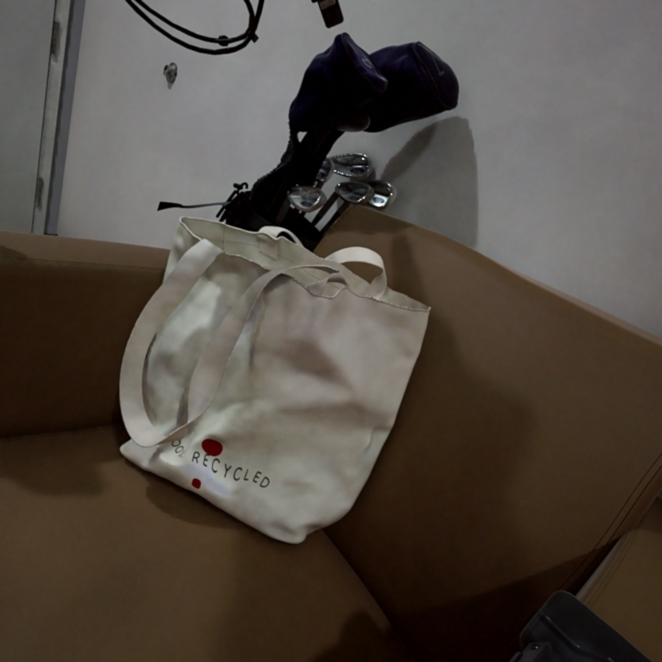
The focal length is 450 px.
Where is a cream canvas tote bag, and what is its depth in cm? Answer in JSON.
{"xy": [306, 333], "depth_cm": 47.2}
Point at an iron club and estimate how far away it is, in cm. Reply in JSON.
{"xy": [356, 197], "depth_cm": 78.4}
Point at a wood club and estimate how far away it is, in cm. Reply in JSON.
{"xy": [347, 119], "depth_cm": 67.6}
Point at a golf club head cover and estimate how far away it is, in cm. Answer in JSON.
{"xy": [343, 82], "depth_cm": 61.2}
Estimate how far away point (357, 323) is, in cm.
49.9
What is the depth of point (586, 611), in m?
0.259
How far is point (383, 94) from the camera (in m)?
0.687
